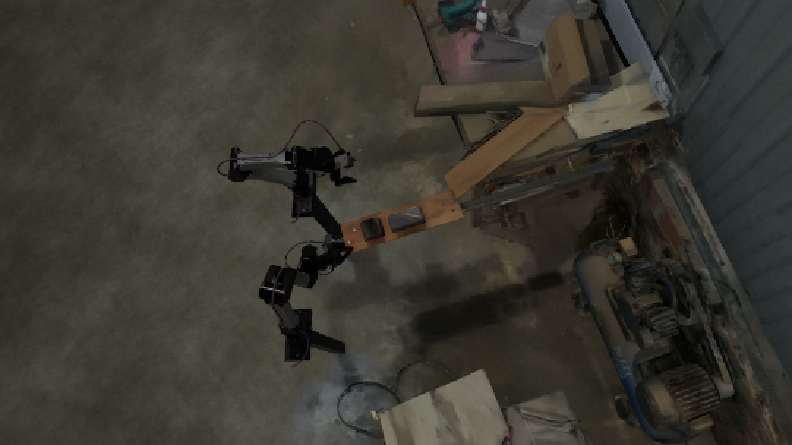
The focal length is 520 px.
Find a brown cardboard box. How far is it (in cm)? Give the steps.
Location: (573, 46)
Edges: (560, 15), (584, 102)
Size in pixels = √((584 - 560)² + (102 - 15)²) = 90 px
Actual size ≈ 37.4 cm
Distance from the camera = focal length × actual size / size in pixels = 520 × 37.4 / 90 = 216.1 cm
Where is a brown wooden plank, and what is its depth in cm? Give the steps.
Location: (445, 210)
Edges: (344, 239), (458, 203)
Size in pixels = √((458 - 344)² + (239 - 203)²) = 120 px
Actual size ≈ 50.0 cm
Distance from the camera = focal length × actual size / size in pixels = 520 × 50.0 / 120 = 216.7 cm
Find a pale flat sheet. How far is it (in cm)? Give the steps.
Location: (595, 120)
Edges: (574, 135), (652, 89)
Size in pixels = √((652 - 574)² + (135 - 89)²) = 91 px
Actual size ≈ 41.4 cm
Distance from the camera = focal length × actual size / size in pixels = 520 × 41.4 / 91 = 236.6 cm
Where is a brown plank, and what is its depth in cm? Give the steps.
Location: (507, 141)
Edges: (449, 188), (548, 111)
Size in pixels = √((548 - 449)² + (188 - 111)²) = 125 px
Actual size ≈ 55.8 cm
Distance from the camera = focal length × actual size / size in pixels = 520 × 55.8 / 125 = 232.1 cm
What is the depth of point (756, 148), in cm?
188.9
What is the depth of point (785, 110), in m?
1.70
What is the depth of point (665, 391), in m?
2.09
